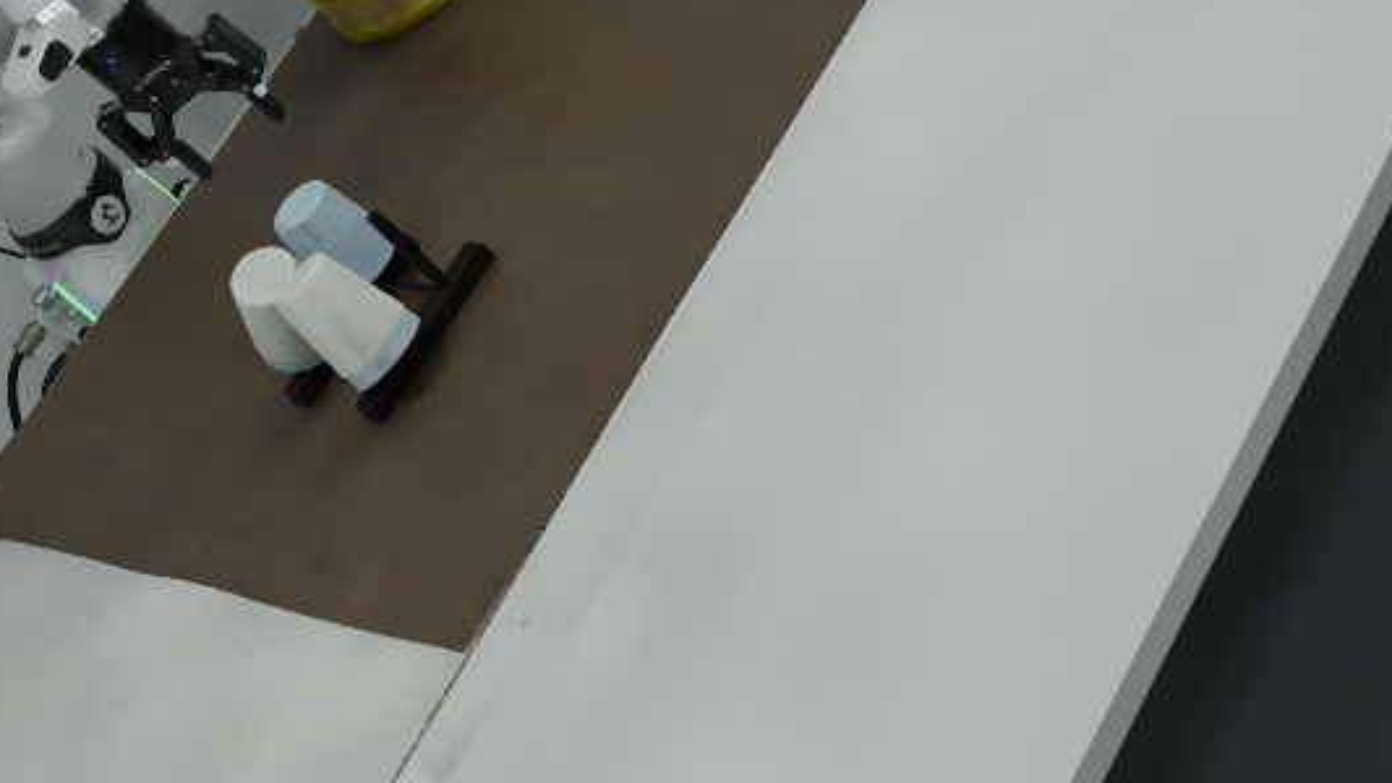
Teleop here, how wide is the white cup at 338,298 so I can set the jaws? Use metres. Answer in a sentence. The real width of the white cup at 338,298 is roughly 0.07 metres.
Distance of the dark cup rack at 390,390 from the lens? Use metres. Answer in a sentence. The distance from the camera to the dark cup rack at 390,390 is 2.67 metres.
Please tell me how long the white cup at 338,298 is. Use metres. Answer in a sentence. The longest side of the white cup at 338,298 is approximately 0.09 metres.
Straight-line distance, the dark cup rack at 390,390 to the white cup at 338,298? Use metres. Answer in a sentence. The Euclidean distance from the dark cup rack at 390,390 to the white cup at 338,298 measures 0.10 metres.
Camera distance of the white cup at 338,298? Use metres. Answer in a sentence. The distance from the camera to the white cup at 338,298 is 2.62 metres.
